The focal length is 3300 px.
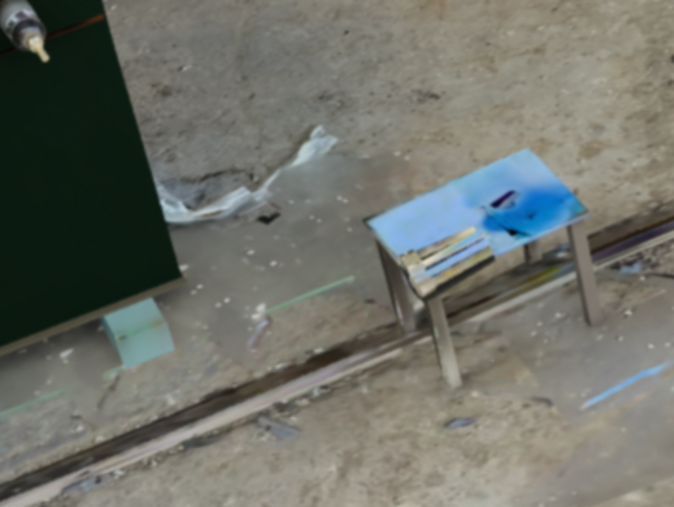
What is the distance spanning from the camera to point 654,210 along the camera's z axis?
467.0 cm

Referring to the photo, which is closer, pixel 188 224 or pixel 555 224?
pixel 555 224

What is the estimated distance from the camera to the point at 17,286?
4.605 metres

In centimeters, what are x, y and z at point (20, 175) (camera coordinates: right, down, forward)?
(-43.1, -10.6, 451.5)

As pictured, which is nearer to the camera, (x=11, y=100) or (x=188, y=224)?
(x=11, y=100)

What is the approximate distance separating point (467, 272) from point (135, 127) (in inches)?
21.00

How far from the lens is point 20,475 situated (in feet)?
14.762

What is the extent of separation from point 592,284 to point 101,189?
69.4 cm

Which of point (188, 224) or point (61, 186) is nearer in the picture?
point (61, 186)

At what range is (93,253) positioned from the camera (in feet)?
15.162

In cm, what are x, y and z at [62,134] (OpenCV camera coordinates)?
(-37.3, -16.2, 450.5)

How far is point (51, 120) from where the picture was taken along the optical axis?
14.724 ft

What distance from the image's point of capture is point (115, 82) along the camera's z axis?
14.738 ft

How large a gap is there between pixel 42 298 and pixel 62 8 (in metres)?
0.452

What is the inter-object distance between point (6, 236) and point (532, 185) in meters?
0.729

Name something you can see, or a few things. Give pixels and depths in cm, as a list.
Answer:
- blue topped stool (515, 189): 445.1 cm
- metal floor rail (68, 465): 449.2 cm
- plastic wrap (230, 202): 489.1 cm

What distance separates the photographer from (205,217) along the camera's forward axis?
191.89 inches

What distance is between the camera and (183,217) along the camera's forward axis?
192.14 inches
